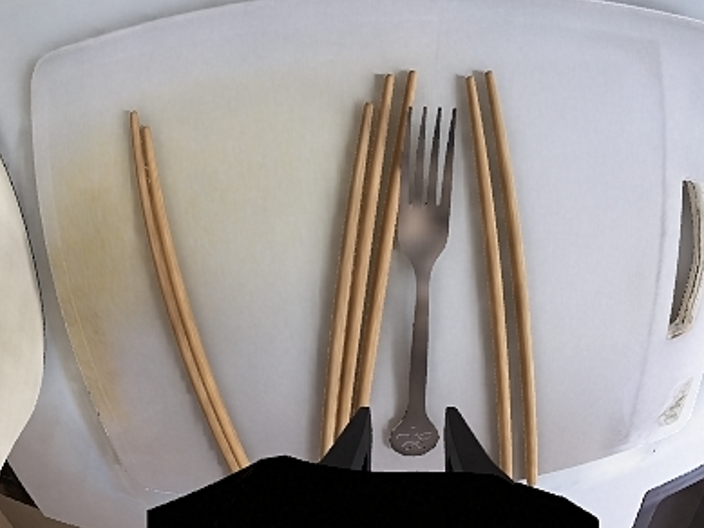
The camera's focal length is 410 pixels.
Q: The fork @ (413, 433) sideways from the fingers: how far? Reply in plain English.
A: 2 mm to the right to line up with the fork.
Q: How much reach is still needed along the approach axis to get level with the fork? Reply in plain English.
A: Roughly 56 mm ahead of the tips.
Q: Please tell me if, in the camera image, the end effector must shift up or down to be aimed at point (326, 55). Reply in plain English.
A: Up from the camera's view.
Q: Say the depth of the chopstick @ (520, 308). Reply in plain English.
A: Close to 187 mm.
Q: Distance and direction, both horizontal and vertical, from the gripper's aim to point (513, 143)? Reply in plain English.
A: You'd go 46 mm to the right and 71 mm up.
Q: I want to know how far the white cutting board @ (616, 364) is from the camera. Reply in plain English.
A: Maybe 207 mm.
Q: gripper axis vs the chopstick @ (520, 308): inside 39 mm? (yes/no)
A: no
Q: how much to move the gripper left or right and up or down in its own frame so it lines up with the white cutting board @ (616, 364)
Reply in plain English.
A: The alignment correction needed for the white cutting board @ (616, 364) in the gripper's own frame is 119 mm to the right and 50 mm down.
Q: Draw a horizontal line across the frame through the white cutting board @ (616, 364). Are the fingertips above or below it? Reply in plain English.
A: In the frame, the fingertips are below the white cutting board @ (616, 364).
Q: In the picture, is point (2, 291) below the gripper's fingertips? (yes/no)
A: No.
